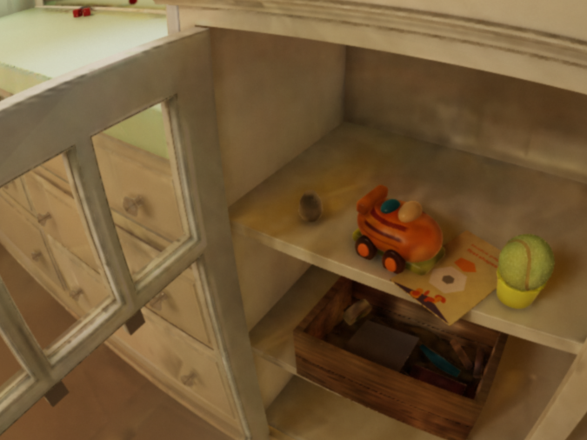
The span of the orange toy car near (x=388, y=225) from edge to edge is 12 centimetres.
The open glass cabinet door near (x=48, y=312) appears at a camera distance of 35 centimetres.
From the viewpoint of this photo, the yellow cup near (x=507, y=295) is 48 centimetres away.
